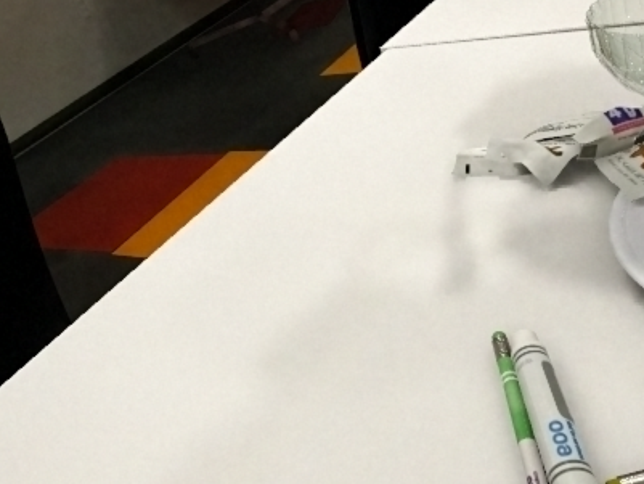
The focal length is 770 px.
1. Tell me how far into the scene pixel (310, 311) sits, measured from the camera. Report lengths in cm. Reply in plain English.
I'd estimate 43.1 cm.
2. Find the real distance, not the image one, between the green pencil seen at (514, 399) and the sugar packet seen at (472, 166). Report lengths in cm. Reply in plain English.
I'd say 21.3 cm.
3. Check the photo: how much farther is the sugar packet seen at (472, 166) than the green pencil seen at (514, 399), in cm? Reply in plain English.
Roughly 17.9 cm.
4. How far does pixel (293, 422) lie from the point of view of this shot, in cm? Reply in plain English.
The depth is 36.1 cm.
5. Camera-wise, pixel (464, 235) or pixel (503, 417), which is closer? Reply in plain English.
Pretty sure it's pixel (503, 417).
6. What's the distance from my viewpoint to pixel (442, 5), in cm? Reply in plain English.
It's 82.4 cm away.
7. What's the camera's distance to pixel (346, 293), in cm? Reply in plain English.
Looks like 43.5 cm.
